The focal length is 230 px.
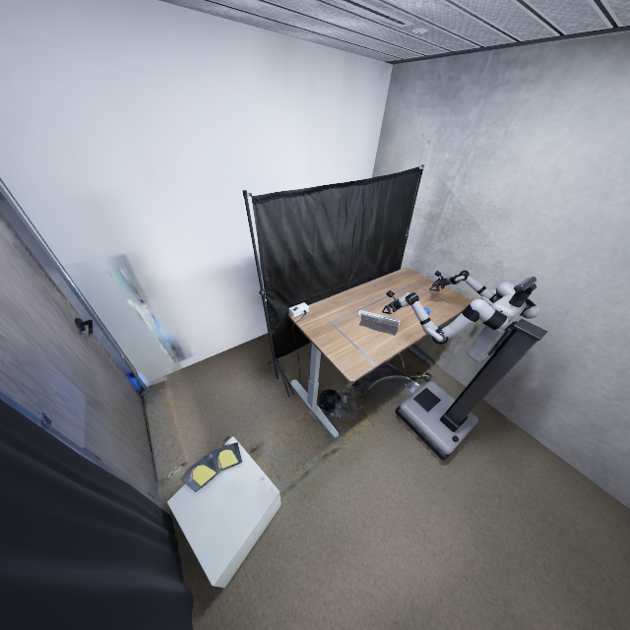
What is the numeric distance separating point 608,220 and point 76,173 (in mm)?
2985

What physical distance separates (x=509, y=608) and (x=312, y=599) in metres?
1.092

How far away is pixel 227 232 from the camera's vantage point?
1.914 meters

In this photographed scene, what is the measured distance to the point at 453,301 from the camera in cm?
203.4

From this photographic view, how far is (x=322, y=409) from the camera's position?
6.964ft

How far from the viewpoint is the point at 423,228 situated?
221.1 centimetres

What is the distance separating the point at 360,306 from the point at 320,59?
70.10 inches

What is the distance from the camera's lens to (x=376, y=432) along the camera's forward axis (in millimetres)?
1992

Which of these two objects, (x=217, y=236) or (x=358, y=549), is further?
(x=217, y=236)

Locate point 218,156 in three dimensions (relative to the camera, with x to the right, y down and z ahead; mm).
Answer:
(-663, -1088, 1594)

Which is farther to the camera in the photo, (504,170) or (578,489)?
(578,489)

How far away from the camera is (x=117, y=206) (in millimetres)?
1435

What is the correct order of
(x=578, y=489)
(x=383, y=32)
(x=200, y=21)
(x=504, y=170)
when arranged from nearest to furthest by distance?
(x=200, y=21)
(x=383, y=32)
(x=504, y=170)
(x=578, y=489)

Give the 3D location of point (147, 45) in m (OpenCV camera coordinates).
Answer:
(-0.846, -1.358, 1.175)

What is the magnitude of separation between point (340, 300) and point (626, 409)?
2.006 m

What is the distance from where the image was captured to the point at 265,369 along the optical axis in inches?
95.67

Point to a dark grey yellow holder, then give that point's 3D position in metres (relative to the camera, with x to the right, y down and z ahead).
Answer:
(205, 468), at (-0.680, 0.948, 1.443)

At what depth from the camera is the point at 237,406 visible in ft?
6.917
